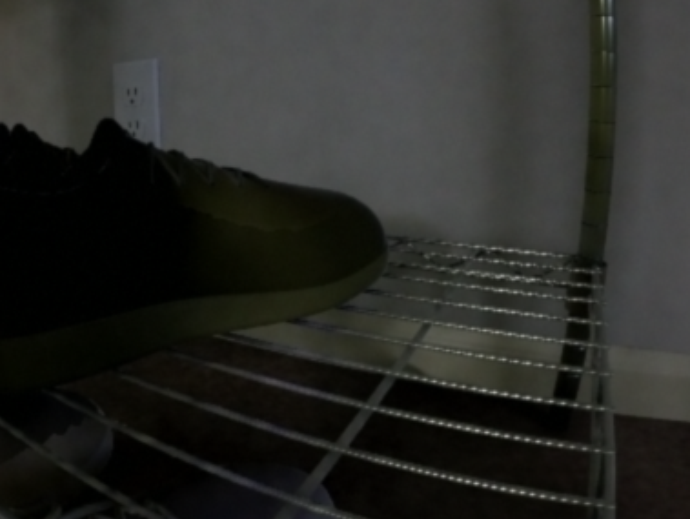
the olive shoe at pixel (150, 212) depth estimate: 233 millimeters
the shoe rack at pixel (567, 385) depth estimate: 407 millimeters
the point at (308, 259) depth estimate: 276 millimeters
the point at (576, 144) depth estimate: 404 millimeters
